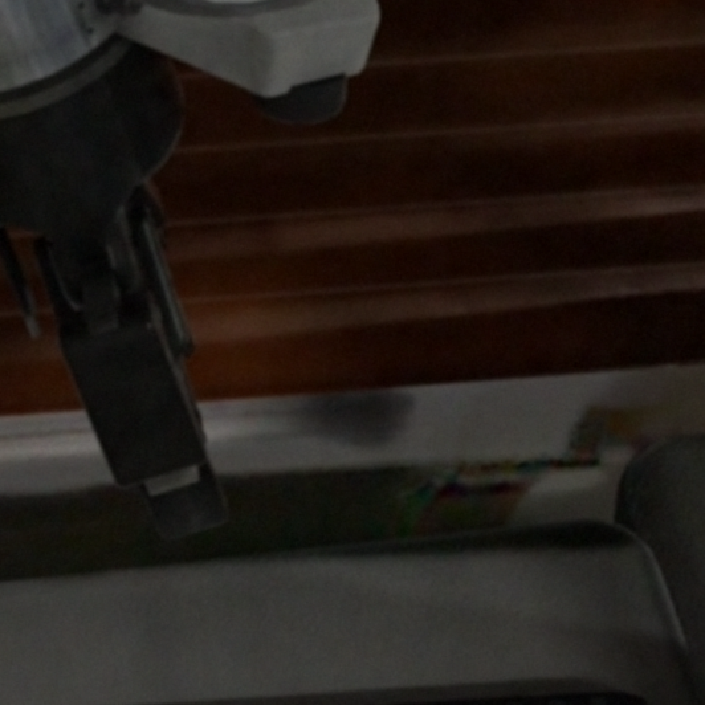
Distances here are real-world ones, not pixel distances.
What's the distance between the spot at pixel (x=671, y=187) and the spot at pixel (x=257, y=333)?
Roughly 0.5 ft.
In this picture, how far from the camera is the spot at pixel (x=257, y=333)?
The camera is 5.8 ft from the spot at pixel (x=257, y=333).
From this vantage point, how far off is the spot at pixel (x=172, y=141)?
Its depth is about 4.8 ft.
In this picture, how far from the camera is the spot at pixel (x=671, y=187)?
It's 5.7 ft away.
